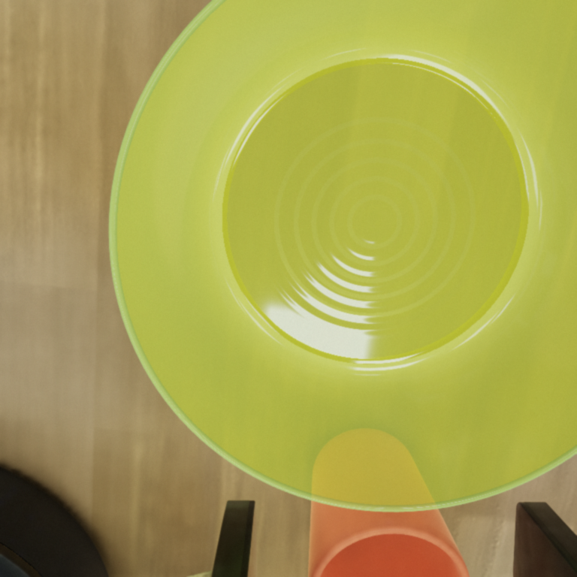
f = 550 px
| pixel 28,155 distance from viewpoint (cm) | 15 |
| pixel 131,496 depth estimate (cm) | 18 |
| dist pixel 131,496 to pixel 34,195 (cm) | 10 |
